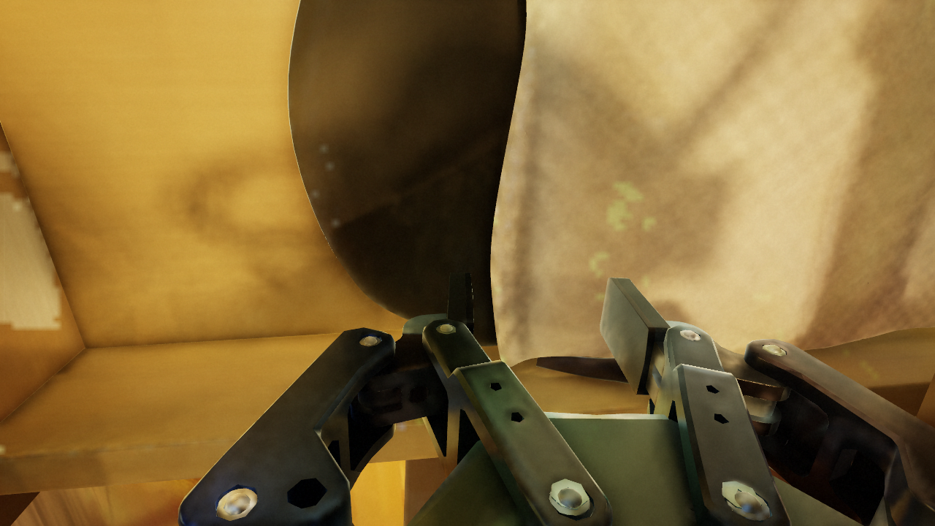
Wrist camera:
In the gripper's own frame, where vertically is the point at x=9, y=183 compared with the gripper's line of pointing, in metres? Format: JSON Use signs: + is down.
Answer:
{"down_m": -0.034}
Determine whether the point at x=918, y=93 or the point at x=580, y=47 is closer to the gripper's fingertip. Format: JSON
Answer:
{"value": "point at x=580, y=47"}
left or right of the jaws: the point at x=9, y=183
Format: JSON
Answer:
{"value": "left"}
How far forward until the jaws are level with the point at x=9, y=183, in metres? Format: JSON
Answer:
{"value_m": 0.036}
